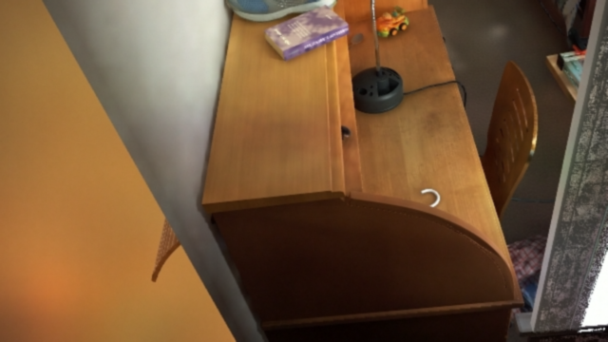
> Seen from the camera, which is farther off, point x=96, y=9 or the wooden chair @ x=502, y=168?
the wooden chair @ x=502, y=168
> distance camera the black desk lamp @ x=383, y=90
Use centimetres.
~172.8 centimeters
> Could you work out the distance between the black desk lamp @ x=383, y=90 and the purple book @ x=323, y=24 in centimetres?
~50.6 centimeters
> At what distance from the camera does the orange toy car @ x=387, y=22 appear in centimetres?
~196.0 centimeters
> Need to know the nearer one: point x=184, y=238 or the purple book @ x=323, y=24.
point x=184, y=238
> In terms of distance to the camera, which is greater: point x=504, y=284 or point x=332, y=208?
point x=504, y=284
> I'd like to know the distance between point x=248, y=136 and the orange toy car @ x=387, y=22. Use centimetres.
~105.7 centimeters
